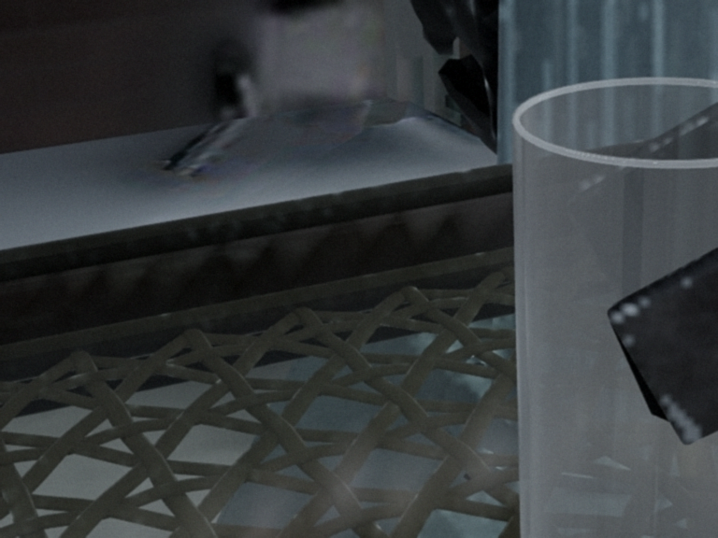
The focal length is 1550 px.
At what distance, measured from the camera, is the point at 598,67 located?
93.4 centimetres

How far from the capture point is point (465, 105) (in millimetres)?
1563

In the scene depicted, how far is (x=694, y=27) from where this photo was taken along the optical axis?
0.93 meters

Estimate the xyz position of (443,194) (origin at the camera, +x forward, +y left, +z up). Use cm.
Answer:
(63.5, -3.5, 3.1)

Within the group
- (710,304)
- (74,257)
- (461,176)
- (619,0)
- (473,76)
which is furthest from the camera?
(473,76)

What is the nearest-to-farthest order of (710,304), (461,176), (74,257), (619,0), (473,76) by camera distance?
(710,304) → (74,257) → (461,176) → (619,0) → (473,76)

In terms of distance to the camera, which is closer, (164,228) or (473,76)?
(164,228)

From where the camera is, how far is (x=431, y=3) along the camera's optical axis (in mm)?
1325

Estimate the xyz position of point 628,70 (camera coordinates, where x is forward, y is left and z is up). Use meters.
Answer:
(0.930, -0.162, 0.119)

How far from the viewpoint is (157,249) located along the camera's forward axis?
594 mm

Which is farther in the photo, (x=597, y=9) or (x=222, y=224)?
(x=597, y=9)

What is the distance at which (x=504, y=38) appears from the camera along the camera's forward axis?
989mm

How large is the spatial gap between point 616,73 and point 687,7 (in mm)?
56

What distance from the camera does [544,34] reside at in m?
0.95

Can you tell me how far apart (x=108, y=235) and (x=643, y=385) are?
34.3 centimetres

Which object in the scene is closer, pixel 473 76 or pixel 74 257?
pixel 74 257

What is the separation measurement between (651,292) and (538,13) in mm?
698

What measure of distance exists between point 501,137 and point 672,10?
150 mm

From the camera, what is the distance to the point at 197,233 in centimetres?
59.9

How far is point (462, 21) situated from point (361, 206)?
0.68m

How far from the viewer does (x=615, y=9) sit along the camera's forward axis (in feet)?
3.02

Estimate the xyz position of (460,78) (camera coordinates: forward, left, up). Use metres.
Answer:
(1.519, -0.100, 0.187)

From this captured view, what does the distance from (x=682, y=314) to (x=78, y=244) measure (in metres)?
0.35
